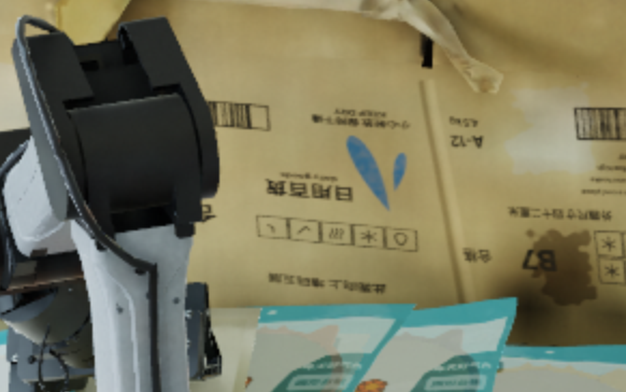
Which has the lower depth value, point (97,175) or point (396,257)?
point (97,175)
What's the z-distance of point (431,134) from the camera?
around 3.11 m
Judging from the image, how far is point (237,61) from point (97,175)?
around 0.51 m
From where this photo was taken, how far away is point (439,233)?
around 3.16 m
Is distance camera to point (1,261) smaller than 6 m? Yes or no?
yes
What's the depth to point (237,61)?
around 3.11 m
